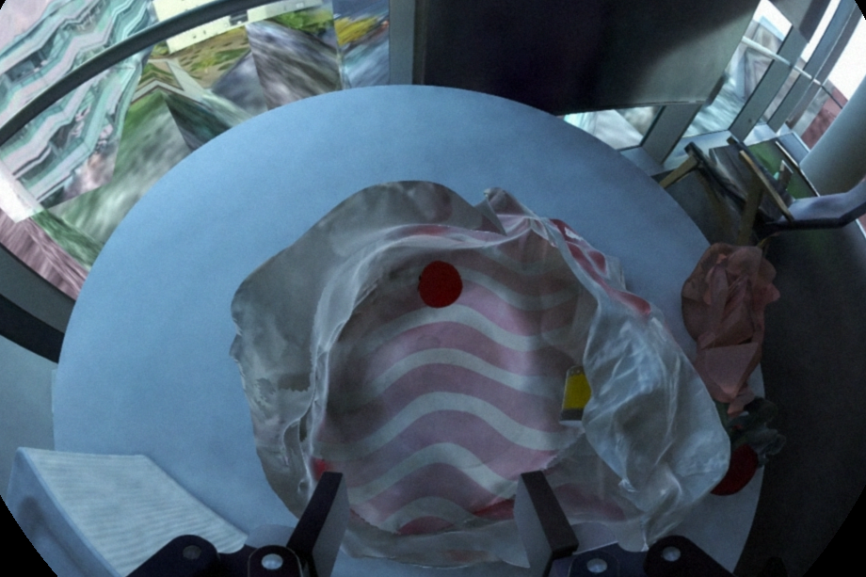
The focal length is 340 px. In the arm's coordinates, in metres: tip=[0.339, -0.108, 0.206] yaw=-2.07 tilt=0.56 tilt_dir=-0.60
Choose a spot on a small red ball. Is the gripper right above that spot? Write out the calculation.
Small red ball: pixel (434, 291)
Spot straight below the gripper: (417, 458)
Gap right in the picture ~ 0.013 m
Gap up in the picture ~ 0.148 m
Picture right, in the arm's axes = (cos(yaw), sin(yaw)) = (cos(-2.07), sin(-2.07)) = (-0.479, -0.878)
Picture up, in the arm's axes = (-sin(yaw), cos(yaw)) = (0.878, -0.479)
Move = gap right * picture right + gap up * picture up = 0.013 * (-0.479, -0.878) + 0.148 * (0.878, -0.479) = (0.124, -0.082) m
Target = tip + move = (0.339, -0.108) + (0.124, -0.082) = (0.463, -0.190) m
Distance to move = sqrt(0.124**2 + (-0.082)**2) = 0.149 m
Lined up (within 0.02 m)? 0.149 >= 0.02, so no
